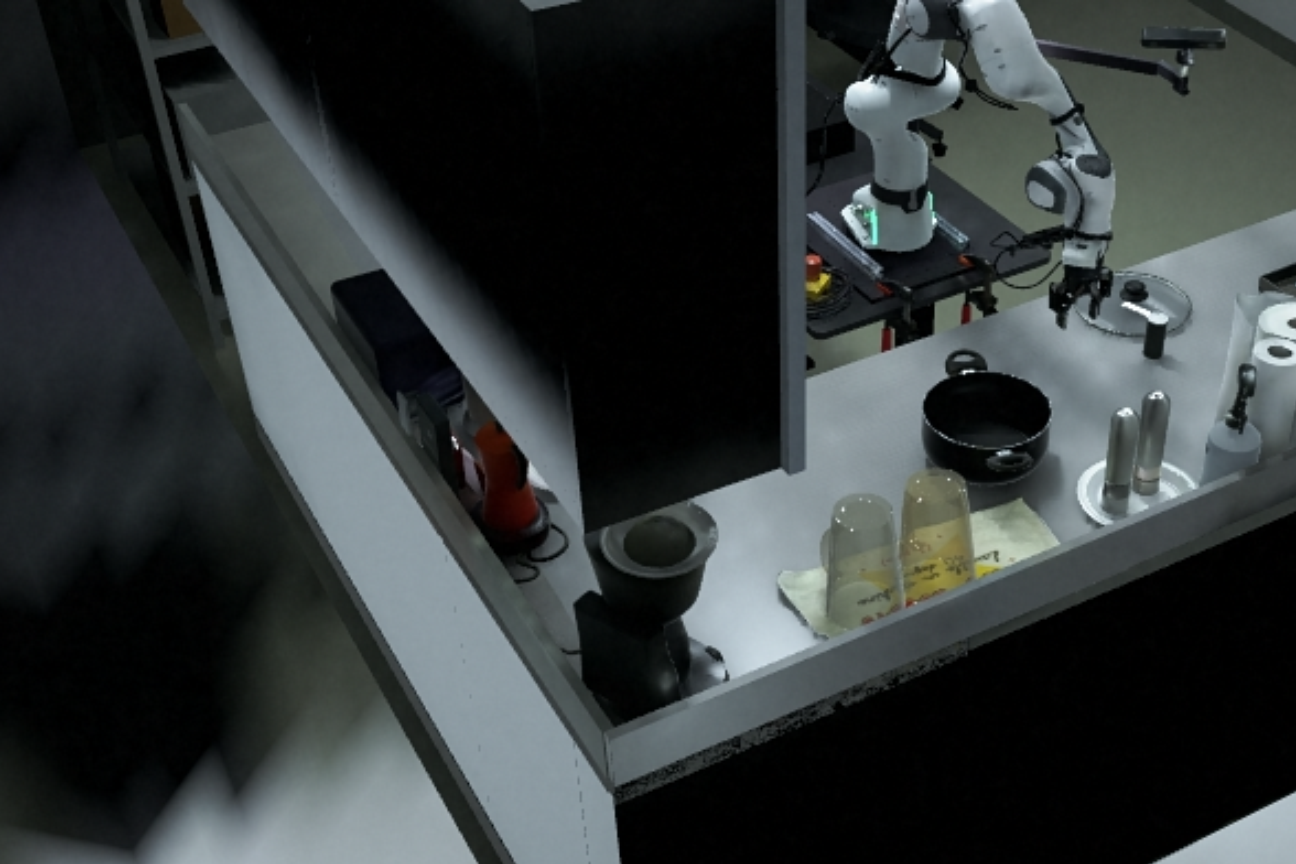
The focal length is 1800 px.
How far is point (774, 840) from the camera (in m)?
3.091
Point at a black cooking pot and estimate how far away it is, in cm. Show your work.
Location: (1010, 417)
Edge pixels: (927, 392), (1042, 458)
Apparent span = sqrt((1042 - 927)**2 + (458 - 392)**2) = 133 px
Real span ~ 25.5 cm
Distance from the camera = focal length * real span / apparent span = 1800 * 25.5 / 133 = 345.1 cm
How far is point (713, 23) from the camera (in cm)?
213.1
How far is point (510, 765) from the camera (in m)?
3.445
